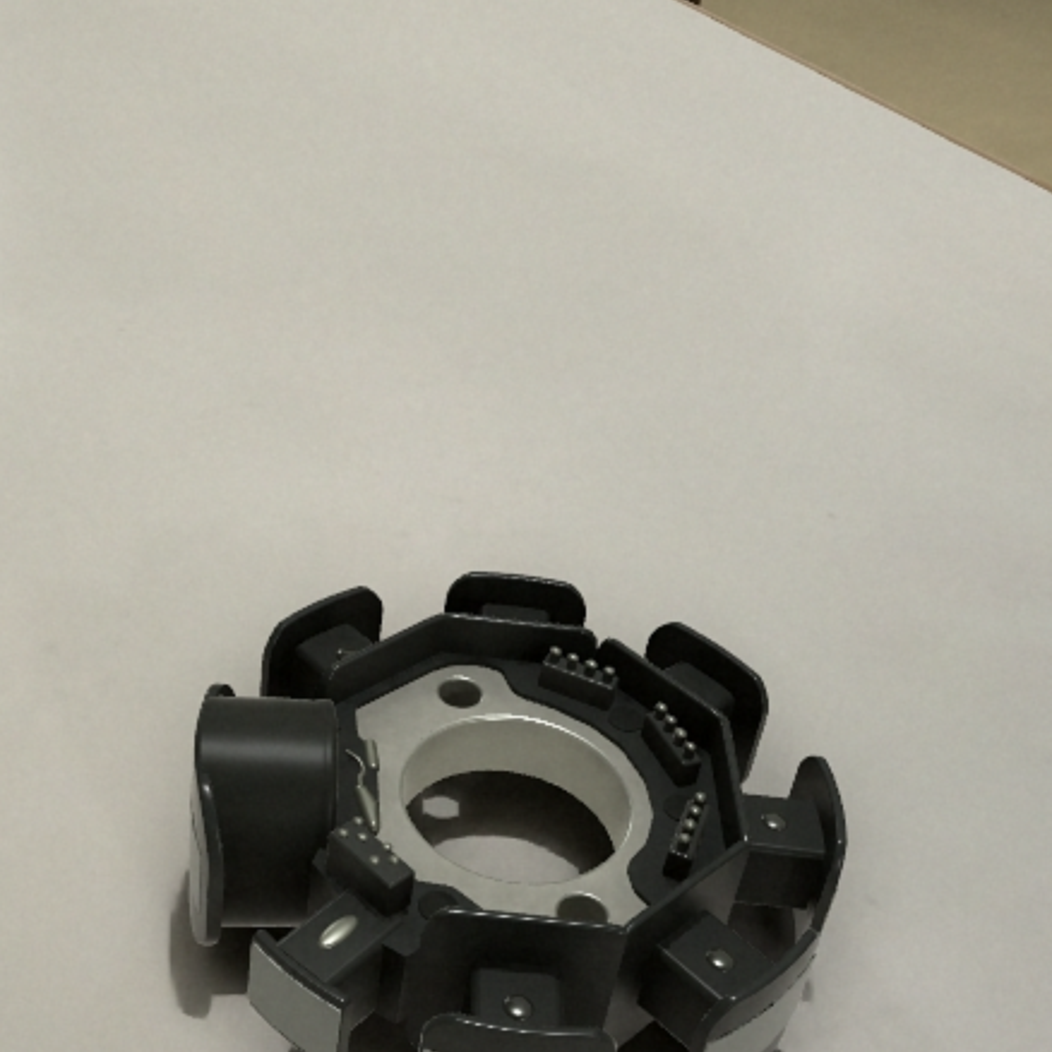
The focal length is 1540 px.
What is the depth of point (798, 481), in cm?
30.8
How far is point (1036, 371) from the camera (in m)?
0.354
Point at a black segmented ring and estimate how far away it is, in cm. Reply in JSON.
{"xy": [495, 966], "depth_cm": 17.7}
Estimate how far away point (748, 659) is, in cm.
26.0
